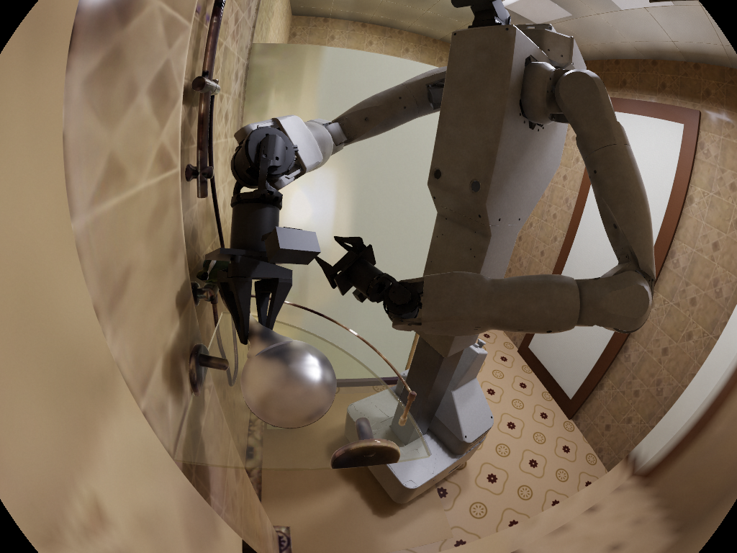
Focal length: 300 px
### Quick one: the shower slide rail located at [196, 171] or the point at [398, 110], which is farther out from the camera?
The point at [398, 110].

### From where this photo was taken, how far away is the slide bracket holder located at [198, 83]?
17.5 inches.

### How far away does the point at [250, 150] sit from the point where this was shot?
11.4 inches.

